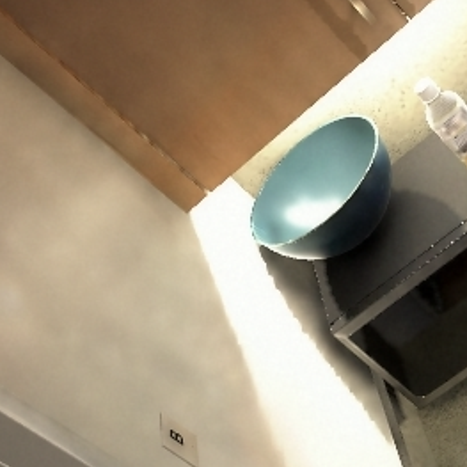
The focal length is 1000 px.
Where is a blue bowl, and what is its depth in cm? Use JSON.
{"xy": [316, 221], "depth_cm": 189.2}
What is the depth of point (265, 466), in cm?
124.6
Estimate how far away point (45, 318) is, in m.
1.045
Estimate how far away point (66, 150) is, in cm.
136.8
